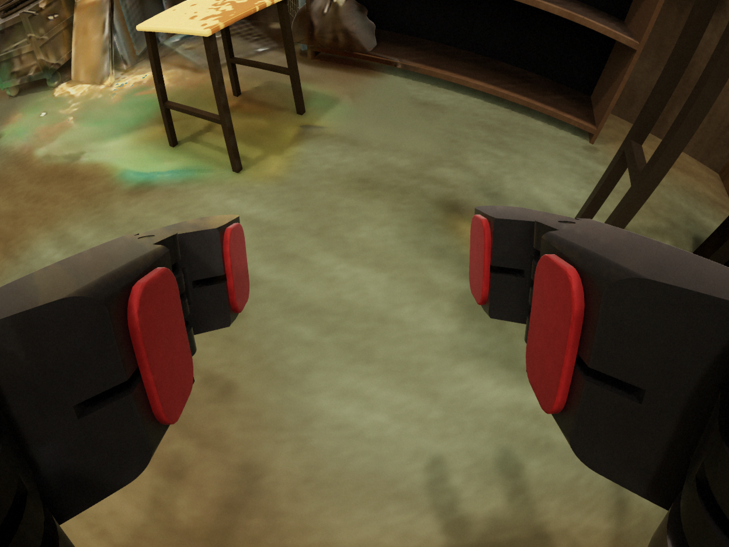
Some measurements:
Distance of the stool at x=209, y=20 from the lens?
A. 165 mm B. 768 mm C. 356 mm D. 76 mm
B
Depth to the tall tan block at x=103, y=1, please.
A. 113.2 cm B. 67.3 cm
A
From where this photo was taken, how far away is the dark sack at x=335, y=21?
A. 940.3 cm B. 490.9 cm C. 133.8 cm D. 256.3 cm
C
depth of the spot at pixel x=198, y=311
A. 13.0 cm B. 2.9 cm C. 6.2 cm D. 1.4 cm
A
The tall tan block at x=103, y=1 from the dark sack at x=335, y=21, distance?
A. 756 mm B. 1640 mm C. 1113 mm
C
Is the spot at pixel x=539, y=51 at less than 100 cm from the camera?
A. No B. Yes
A
